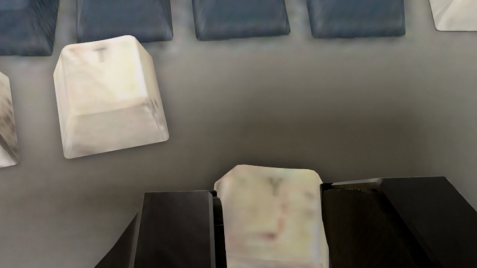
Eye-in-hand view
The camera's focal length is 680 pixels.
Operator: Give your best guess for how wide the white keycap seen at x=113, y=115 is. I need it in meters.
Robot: About 0.018 m.
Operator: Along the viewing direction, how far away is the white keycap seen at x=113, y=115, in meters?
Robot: It's 0.112 m away.
